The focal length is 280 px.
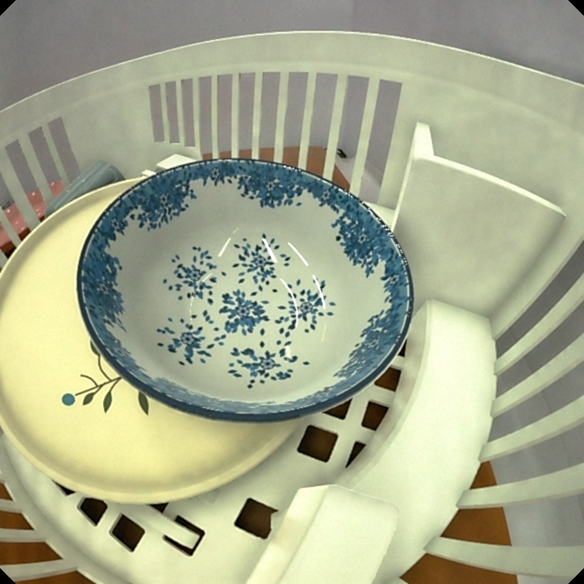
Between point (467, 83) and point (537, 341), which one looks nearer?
point (537, 341)

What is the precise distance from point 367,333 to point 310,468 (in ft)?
0.20

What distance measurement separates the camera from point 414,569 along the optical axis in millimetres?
69

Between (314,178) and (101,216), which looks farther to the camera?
(314,178)

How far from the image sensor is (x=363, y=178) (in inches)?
13.60

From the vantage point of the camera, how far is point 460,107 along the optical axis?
0.12 m

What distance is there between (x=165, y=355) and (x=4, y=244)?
33.2cm

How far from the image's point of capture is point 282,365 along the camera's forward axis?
107mm

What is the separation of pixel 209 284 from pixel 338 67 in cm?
16.8

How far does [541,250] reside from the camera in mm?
87

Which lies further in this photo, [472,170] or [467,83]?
[467,83]

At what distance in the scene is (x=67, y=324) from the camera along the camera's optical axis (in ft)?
0.35

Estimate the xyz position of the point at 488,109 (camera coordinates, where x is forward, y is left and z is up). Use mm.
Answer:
(111, -118, 110)

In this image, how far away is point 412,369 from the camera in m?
0.12

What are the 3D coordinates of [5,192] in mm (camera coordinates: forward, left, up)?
(358, 657, 227)

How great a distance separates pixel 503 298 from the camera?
0.366 ft

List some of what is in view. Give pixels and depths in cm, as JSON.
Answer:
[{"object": "white plastic basket", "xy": [474, 203], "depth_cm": 9.2}]

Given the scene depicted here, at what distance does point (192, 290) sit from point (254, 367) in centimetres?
4.7
